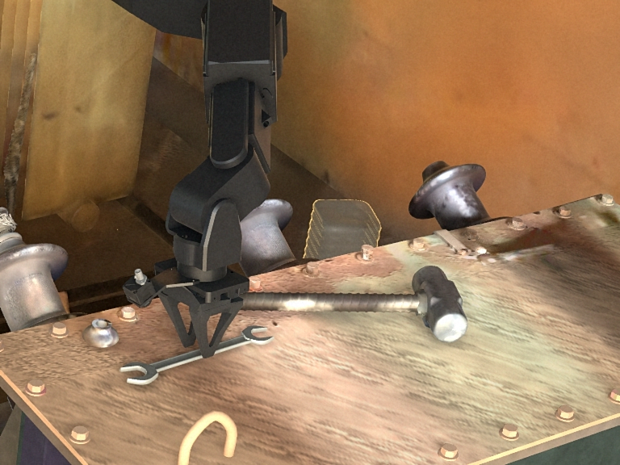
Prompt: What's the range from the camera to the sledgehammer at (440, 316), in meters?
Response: Looks like 2.22 m.

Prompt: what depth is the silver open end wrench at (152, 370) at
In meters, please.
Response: It's 2.07 m away.

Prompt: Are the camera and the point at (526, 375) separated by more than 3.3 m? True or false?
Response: False.

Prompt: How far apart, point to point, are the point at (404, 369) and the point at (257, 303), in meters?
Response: It's about 0.20 m.

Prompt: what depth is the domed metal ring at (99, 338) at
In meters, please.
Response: Roughly 2.10 m.

